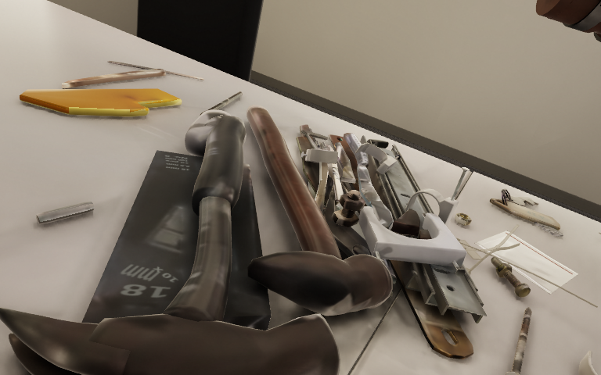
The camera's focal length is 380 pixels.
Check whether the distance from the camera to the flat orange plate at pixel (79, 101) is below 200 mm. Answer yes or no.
No.
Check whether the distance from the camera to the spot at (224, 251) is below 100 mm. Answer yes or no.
No.
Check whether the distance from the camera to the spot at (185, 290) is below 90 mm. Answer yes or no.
No.
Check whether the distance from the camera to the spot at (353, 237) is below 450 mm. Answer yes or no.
Yes.
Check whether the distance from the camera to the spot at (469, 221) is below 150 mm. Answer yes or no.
No.
